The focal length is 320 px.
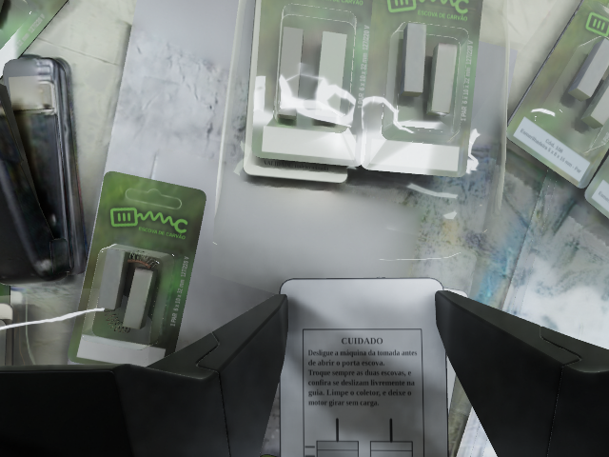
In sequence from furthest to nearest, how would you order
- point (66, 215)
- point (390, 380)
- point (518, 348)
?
point (66, 215)
point (390, 380)
point (518, 348)

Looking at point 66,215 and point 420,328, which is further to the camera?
point 66,215

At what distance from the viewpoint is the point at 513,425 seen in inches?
2.51

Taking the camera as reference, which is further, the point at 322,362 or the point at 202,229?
the point at 202,229

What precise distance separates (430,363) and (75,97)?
0.217 metres

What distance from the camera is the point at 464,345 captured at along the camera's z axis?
81 millimetres

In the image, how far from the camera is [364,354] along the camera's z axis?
4.04 inches

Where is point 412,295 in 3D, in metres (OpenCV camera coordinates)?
(0.036, 0.022, 0.102)

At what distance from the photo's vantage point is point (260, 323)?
0.078 metres

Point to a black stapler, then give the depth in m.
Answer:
(23, 224), 0.150 m

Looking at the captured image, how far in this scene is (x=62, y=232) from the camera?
6.83 inches

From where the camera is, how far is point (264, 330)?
0.078m

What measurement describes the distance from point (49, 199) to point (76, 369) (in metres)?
0.179

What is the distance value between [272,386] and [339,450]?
0.041 meters

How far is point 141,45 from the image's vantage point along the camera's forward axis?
17.7 centimetres

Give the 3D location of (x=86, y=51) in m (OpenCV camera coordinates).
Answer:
(-0.118, -0.096, 0.180)

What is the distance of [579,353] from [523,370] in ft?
0.033

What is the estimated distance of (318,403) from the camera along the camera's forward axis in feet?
0.339

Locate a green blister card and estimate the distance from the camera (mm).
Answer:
[134, 211], 178 mm
